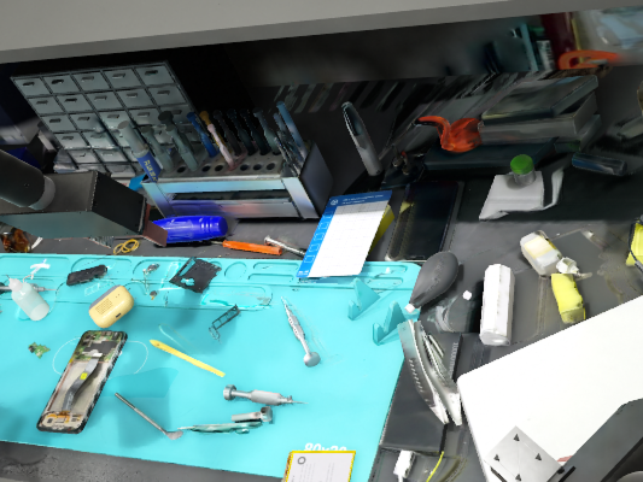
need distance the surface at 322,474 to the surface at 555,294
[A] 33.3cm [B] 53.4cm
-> A
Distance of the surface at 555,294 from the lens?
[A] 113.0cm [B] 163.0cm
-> A
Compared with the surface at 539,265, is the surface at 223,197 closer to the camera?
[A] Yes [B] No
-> B
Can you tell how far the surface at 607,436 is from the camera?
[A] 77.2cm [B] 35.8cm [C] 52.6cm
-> C
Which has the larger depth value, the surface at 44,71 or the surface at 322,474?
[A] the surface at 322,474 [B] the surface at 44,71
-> B
